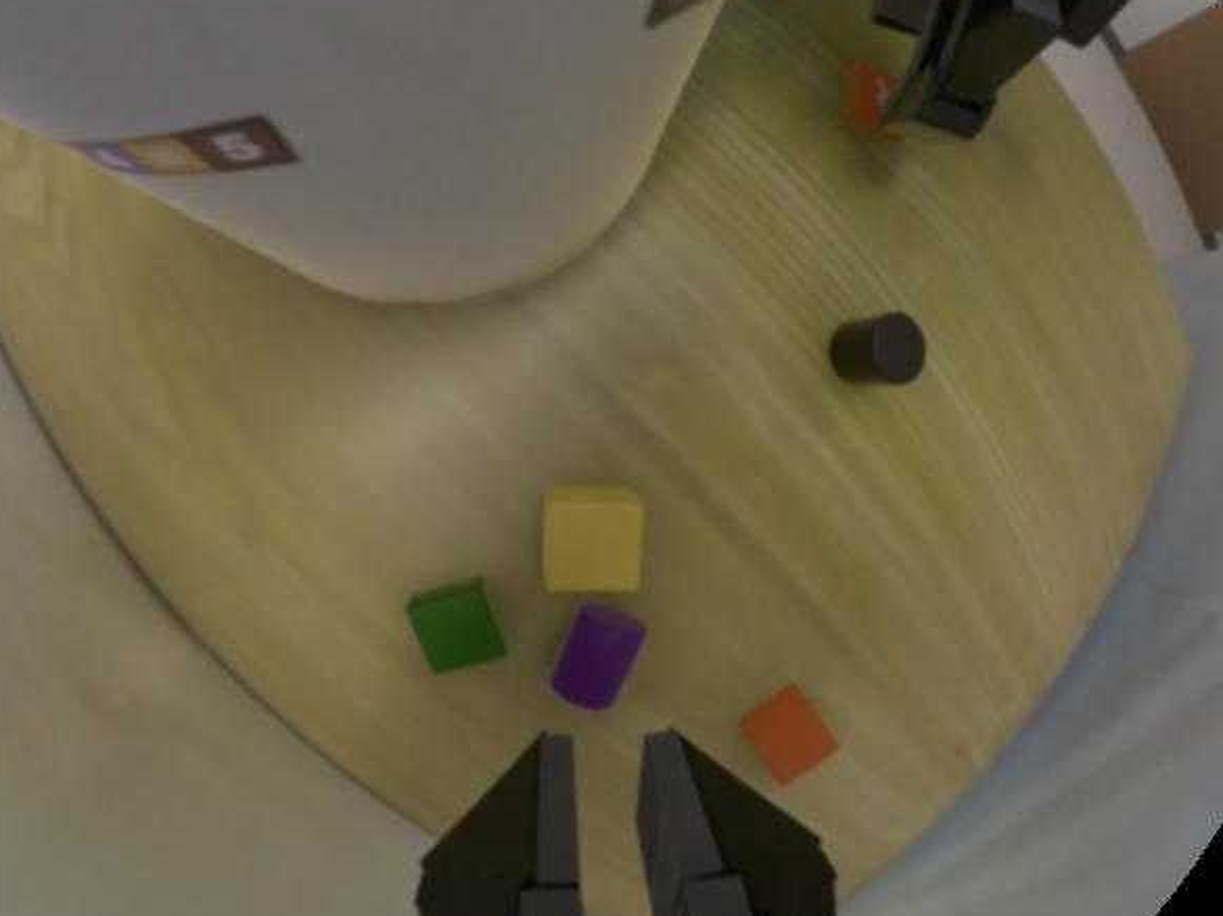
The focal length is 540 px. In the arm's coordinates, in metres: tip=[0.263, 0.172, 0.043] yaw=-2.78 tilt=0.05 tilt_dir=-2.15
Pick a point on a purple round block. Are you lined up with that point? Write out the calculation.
Purple round block: pixel (594, 655)
Going straight down, the gripper lands at: (568, 594)
Error right in the image ≈ 0.008 m
Error up in the image ≈ -0.013 m
Image right, in the arm's axes = (cos(yaw), sin(yaw)) = (cos(-2.78), sin(-2.78)) = (-0.935, -0.354)
Image up, in the arm's axes = (-sin(yaw), cos(yaw)) = (0.354, -0.935)
Move = error right × image right + error up × image up = 0.008 × (-0.935, -0.354) + (-0.013) × (0.354, -0.935) = (-0.012, 0.009) m
Goal = tip + move = (0.263, 0.172) + (-0.012, 0.009) = (0.251, 0.181) m
Length of the move = √((-0.012)² + 0.009²) = 0.015 m
Lined up (within 0.02 m)? 0.015 < 0.02, so yes
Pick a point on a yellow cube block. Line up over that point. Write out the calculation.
Yellow cube block: pixel (578, 515)
Going straight down, the gripper lands at: (568, 594)
Error right in the image ≈ 0.001 m
Error up in the image ≈ 0.039 m
Image right, in the arm's axes = (cos(yaw), sin(yaw)) = (cos(-2.78), sin(-2.78)) = (-0.935, -0.354)
Image up, in the arm's axes = (-sin(yaw), cos(yaw)) = (0.354, -0.935)
Move = error right × image right + error up × image up = 0.001 × (-0.935, -0.354) + 0.039 × (0.354, -0.935) = (0.013, -0.037) m
Goal = tip + move = (0.263, 0.172) + (0.013, -0.037) = (0.276, 0.135) m
Length of the move = √(0.013² + (-0.037)²) = 0.039 m
Already lined up (within 0.02 m)? 0.039 ≥ 0.02, so no
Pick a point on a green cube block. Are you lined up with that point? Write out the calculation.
Green cube block: pixel (456, 636)
Going straight down, the gripper lands at: (568, 594)
Error right in the image ≈ -0.043 m
Error up in the image ≈ -0.011 m
Image right, in the arm's axes = (cos(yaw), sin(yaw)) = (cos(-2.78), sin(-2.78)) = (-0.935, -0.354)
Image up, in the arm's axes = (-sin(yaw), cos(yaw)) = (0.354, -0.935)
Move = error right × image right + error up × image up = -0.043 × (-0.935, -0.354) + (-0.011) × (0.354, -0.935) = (0.036, 0.026) m
Goal = tip + move = (0.263, 0.172) + (0.036, 0.026) = (0.299, 0.198) m
Length of the move = √(0.036² + 0.026²) = 0.044 m
Lined up (within 0.02 m)? 0.044 ≥ 0.02, so no
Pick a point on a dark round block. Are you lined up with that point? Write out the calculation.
Dark round block: pixel (895, 344)
Going straight down, the gripper lands at: (568, 594)
Error right in the image ≈ 0.118 m
Error up in the image ≈ 0.098 m
Image right, in the arm's axes = (cos(yaw), sin(yaw)) = (cos(-2.78), sin(-2.78)) = (-0.935, -0.354)
Image up, in the arm's axes = (-sin(yaw), cos(yaw)) = (0.354, -0.935)
Move = error right × image right + error up × image up = 0.118 × (-0.935, -0.354) + 0.098 × (0.354, -0.935) = (-0.076, -0.133) m
Goal = tip + move = (0.263, 0.172) + (-0.076, -0.133) = (0.187, 0.039) m
Length of the move = √((-0.076)² + (-0.133)²) = 0.153 m
Lined up (within 0.02 m)? 0.153 ≥ 0.02, so no
